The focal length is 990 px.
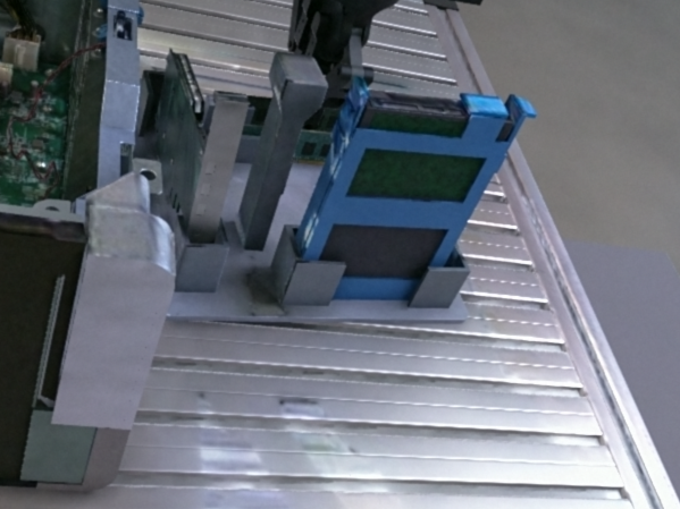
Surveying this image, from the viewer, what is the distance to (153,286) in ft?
1.335

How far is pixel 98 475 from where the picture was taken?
0.498 meters

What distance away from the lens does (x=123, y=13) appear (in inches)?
20.22

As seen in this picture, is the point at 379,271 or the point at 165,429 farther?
the point at 379,271

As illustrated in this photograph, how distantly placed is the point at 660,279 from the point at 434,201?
0.819 metres

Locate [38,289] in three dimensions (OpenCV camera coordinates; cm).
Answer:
(-12.3, 1.4, 40.5)

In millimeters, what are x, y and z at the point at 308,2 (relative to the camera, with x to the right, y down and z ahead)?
(-23, -179, 710)

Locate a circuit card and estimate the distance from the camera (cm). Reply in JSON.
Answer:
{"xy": [192, 185], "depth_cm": 60.5}

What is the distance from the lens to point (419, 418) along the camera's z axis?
0.616 metres

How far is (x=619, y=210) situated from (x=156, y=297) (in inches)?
72.40

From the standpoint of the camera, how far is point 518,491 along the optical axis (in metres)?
0.607

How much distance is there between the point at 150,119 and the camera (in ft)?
2.413

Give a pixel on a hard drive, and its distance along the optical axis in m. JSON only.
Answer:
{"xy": [414, 217], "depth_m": 0.621}

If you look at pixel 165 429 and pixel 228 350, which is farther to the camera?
pixel 228 350

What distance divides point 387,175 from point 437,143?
0.116ft

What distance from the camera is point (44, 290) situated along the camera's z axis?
1.331 feet

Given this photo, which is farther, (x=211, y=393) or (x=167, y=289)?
(x=211, y=393)

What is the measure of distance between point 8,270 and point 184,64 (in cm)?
31.6

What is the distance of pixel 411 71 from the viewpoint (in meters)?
0.918
